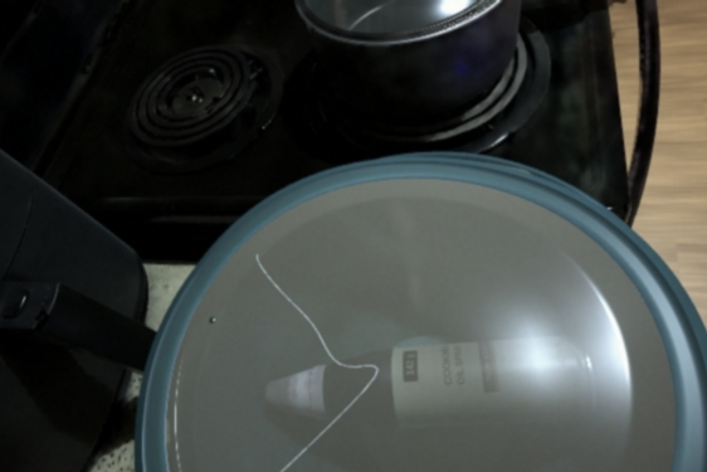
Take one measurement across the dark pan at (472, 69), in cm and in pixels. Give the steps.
Real span ~ 16.5 cm
Opposite edges: (320, 61), (511, 58)
Span in the image = sqrt((511 - 320)**2 + (61 - 58)**2) = 191 px
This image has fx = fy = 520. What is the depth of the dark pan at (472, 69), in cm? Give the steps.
Depth = focal length * real span / span in the image = 520 * 16.5 / 191 = 44.9 cm
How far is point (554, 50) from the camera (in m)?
0.484
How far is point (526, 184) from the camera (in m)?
0.317
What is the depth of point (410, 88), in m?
0.428
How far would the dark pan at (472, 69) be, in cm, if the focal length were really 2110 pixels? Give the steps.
Depth = focal length * real span / span in the image = 2110 * 16.5 / 191 = 182.3 cm
